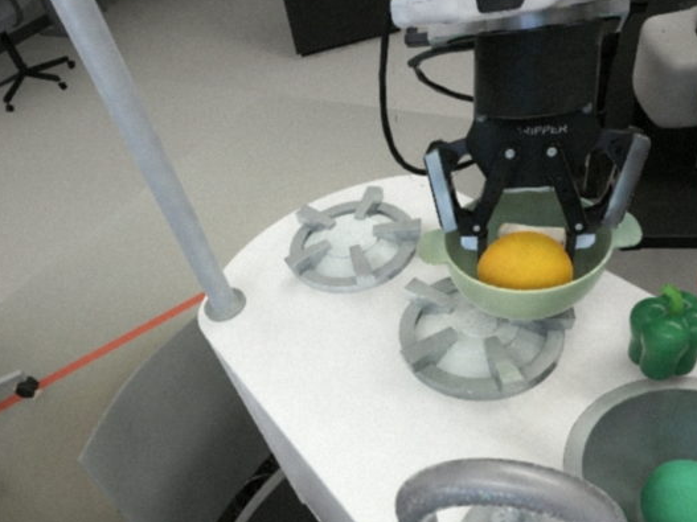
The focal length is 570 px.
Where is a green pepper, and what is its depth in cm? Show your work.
Position in the image: (663, 320)
Endpoints: (642, 372), (690, 293)
Size in the image = sqrt((690 - 642)^2 + (372 - 293)^2) = 92 px
True size ≈ 6.3 cm
Distance from the camera = focal length * true size / size in the image = 570 * 6.3 / 92 = 39.0 cm
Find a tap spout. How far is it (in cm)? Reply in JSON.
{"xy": [419, 497], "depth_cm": 24.6}
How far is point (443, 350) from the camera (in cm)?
45.3
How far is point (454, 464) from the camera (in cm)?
23.8
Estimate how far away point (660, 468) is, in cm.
38.7
